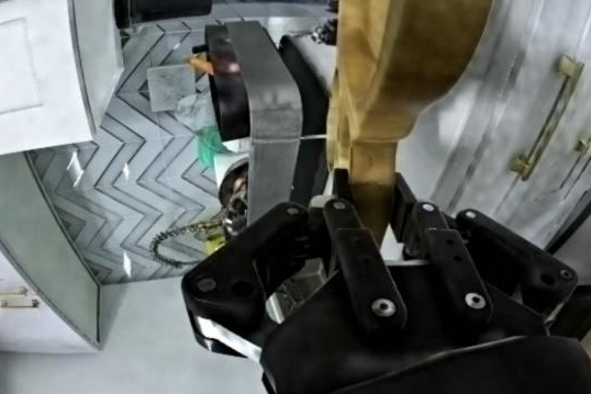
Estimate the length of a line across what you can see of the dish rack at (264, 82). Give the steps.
True span ~ 11.0 cm
Edge pixels: (218, 127), (304, 101)
Span in the image = sqrt((304 - 218)**2 + (127 - 101)**2) = 90 px
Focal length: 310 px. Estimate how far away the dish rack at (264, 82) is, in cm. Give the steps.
Depth = focal length * true span / span in the image = 310 * 11.0 / 90 = 37.9 cm
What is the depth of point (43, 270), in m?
0.631
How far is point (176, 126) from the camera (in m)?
0.805
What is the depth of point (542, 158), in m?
0.361
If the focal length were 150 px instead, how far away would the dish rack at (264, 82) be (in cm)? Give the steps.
Depth = focal length * true span / span in the image = 150 * 11.0 / 90 = 18.3 cm
